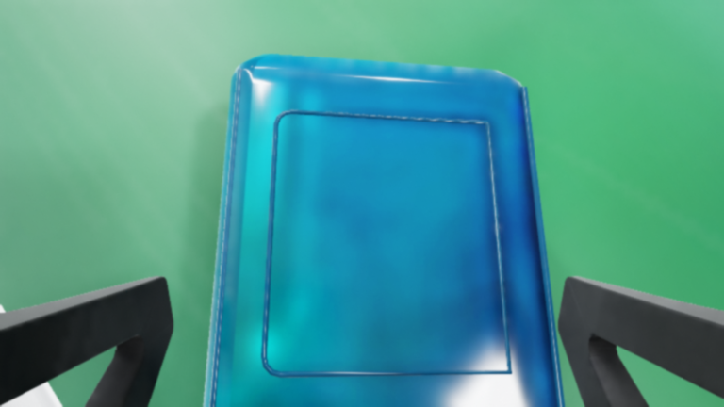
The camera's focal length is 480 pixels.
Distance of the spot at pixel (481, 180) from the lens, in centimeters?
13.4 centimeters
Give me the range from the camera to the spot at pixel (317, 302). Measure in centimeters.
11.9 centimeters
What's the camera depth reading for the spot at pixel (423, 310), in centimeters?
12.1 centimeters
